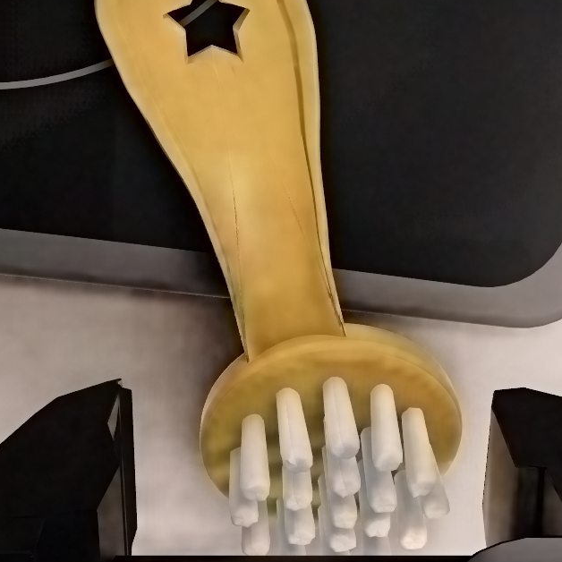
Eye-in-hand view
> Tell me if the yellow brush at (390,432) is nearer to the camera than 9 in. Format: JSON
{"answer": true}
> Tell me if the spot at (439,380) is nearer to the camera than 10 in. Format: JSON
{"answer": true}
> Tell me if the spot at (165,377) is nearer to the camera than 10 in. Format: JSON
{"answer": true}
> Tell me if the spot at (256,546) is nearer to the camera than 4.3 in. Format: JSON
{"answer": false}
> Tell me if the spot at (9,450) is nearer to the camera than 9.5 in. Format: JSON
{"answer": true}
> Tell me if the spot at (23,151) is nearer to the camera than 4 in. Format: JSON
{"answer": false}
